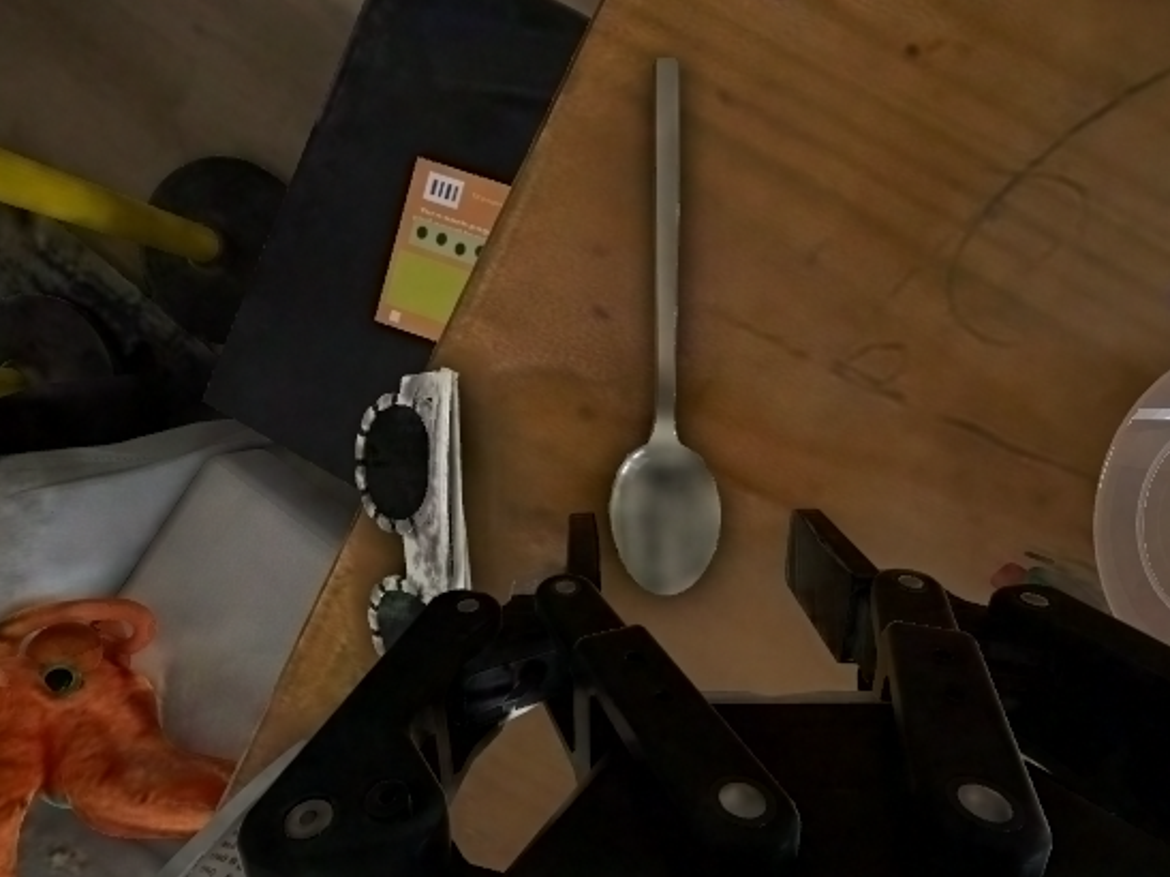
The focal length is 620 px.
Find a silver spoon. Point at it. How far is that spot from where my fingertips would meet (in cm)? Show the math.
Where the fingertips would meet: at (689, 539), depth ≈ 16.6 cm
Silver spoon: at (664, 473), depth ≈ 20.6 cm
Ahead = object depth − fingertip depth = 20.6 − 16.6 = 4.0 cm
Right of the fingertips ≈ 0.1 cm
Down from the fingertips ≈ -1.8 cm
Total distance = √(ahead² + right² + down²) = √(4.0² + 0.1² + (-1.8)²) = 4.4 cm
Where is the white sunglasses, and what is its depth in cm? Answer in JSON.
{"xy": [418, 484], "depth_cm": 19.8}
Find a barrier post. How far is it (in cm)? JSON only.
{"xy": [199, 225], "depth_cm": 107.9}
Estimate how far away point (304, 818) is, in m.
0.071
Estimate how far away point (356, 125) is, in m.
0.725
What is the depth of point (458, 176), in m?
0.708
